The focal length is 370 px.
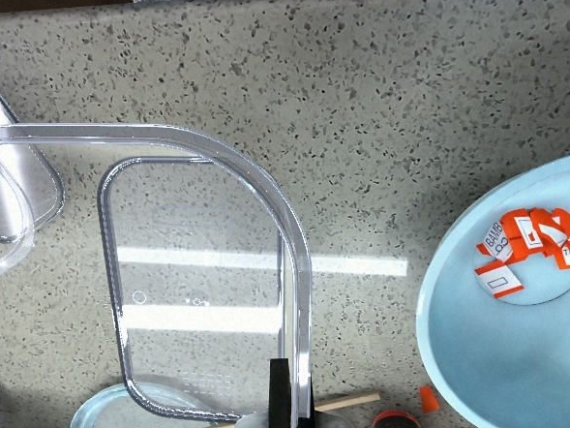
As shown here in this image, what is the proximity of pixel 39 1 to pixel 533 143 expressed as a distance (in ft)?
2.157

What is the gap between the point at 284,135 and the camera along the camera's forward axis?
0.270m

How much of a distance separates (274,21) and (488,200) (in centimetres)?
17.4

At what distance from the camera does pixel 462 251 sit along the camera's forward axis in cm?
26.2

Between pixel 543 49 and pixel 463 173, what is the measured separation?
8.7 cm

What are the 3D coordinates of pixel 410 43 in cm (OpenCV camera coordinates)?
(8.1, -11.0, 24.1)

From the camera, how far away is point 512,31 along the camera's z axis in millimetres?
231

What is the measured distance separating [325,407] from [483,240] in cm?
19.3

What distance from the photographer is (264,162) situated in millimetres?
278

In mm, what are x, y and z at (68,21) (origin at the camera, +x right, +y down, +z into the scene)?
(-157, -139, 267)

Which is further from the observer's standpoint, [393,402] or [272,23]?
[393,402]

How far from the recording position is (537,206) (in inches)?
10.08

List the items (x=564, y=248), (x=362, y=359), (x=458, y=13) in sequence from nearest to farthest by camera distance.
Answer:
(x=458, y=13), (x=564, y=248), (x=362, y=359)

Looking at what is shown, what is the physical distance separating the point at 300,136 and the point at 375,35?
81 mm

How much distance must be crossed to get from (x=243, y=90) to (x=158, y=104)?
6.6cm

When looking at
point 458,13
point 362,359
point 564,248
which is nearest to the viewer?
point 458,13

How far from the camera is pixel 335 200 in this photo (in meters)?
0.280

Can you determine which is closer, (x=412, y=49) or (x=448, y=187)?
(x=412, y=49)

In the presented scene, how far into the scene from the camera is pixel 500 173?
258mm

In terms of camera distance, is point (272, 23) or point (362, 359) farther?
point (362, 359)

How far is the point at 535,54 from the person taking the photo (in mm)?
233

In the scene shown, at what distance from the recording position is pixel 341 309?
30.8cm

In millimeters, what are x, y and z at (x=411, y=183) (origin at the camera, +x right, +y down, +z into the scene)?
(91, -22, 268)
